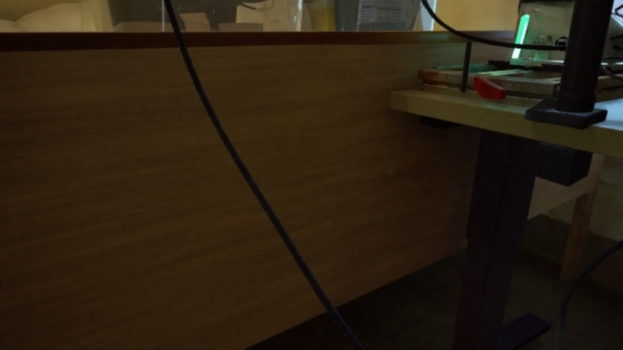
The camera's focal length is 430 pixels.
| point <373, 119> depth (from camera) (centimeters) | 74 |
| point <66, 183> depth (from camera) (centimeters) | 49 |
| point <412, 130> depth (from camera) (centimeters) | 81 |
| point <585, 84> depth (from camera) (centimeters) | 48 |
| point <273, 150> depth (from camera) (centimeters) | 63 |
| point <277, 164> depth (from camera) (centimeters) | 64 |
